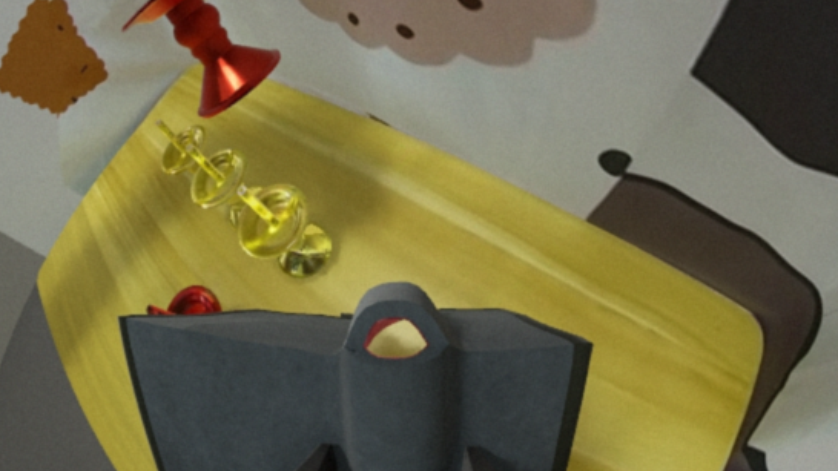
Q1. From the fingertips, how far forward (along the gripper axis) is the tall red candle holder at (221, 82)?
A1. ~0.119 meters

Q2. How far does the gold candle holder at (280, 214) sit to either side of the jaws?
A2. Left by 0.116 meters

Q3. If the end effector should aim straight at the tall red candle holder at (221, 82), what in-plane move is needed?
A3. Left by 0.103 meters, up by 0.117 meters

